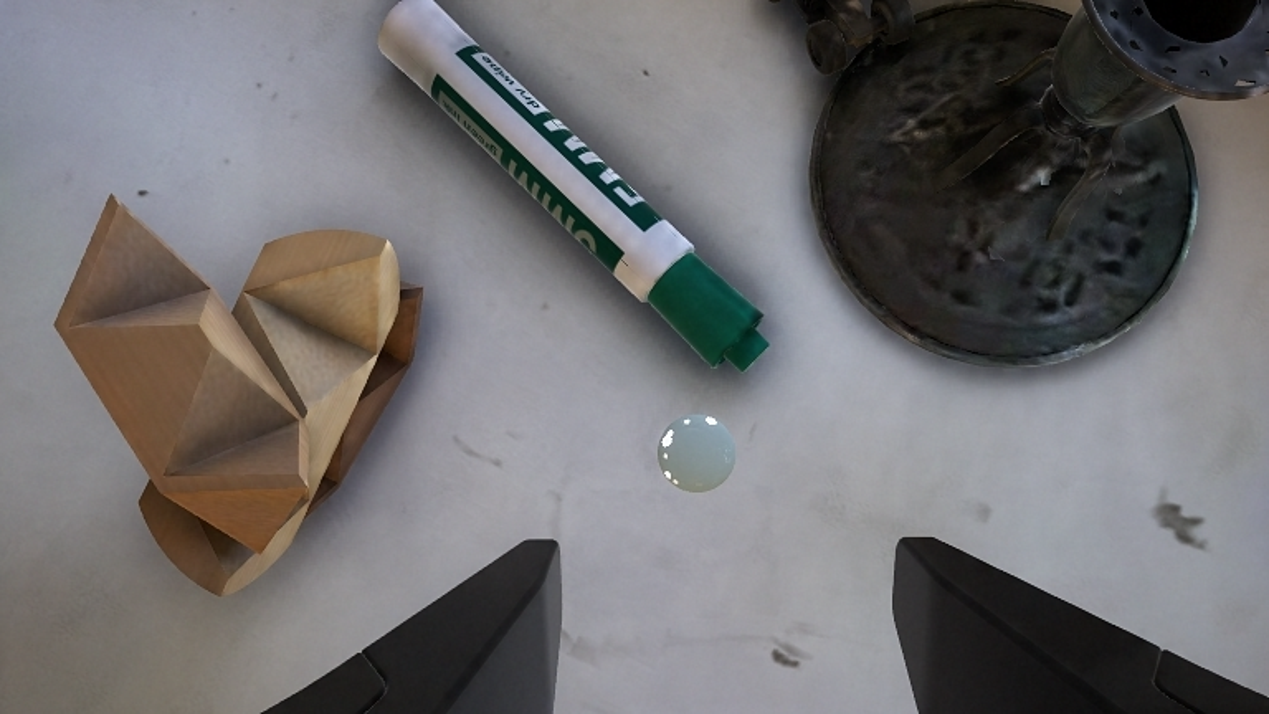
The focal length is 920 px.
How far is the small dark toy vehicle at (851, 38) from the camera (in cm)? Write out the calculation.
Actual size ≈ 2.5 cm
Opposite edges: (805, 38), (908, 38)
Size in pixels = 908 - 805 = 103 px
Depth = focal length * actual size / size in pixels = 920 * 2.5 / 103 = 22.3 cm
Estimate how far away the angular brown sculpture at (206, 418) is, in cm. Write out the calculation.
Actual size ≈ 5.9 cm
Opposite edges: (89, 244), (279, 527)
Size in pixels = sqrt((279 - 89)^2 + (527 - 244)^2) = 341 px
Depth = focal length * actual size / size in pixels = 920 * 5.9 / 341 = 15.9 cm
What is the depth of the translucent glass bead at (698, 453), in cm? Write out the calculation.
Actual size ≈ 1.8 cm
Opposite edges: (657, 453), (735, 453)
Size in pixels = 735 - 657 = 78 px
Depth = focal length * actual size / size in pixels = 920 * 1.8 / 78 = 21.2 cm
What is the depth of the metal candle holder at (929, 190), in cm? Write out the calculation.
Actual size ≈ 9.4 cm
Opposite edges: (809, 184), (1197, 184)
Size in pixels = 1197 - 809 = 388 px
Depth = focal length * actual size / size in pixels = 920 * 9.4 / 388 = 22.3 cm
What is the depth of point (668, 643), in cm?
21.1
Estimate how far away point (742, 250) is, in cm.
22.7
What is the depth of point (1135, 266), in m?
0.216
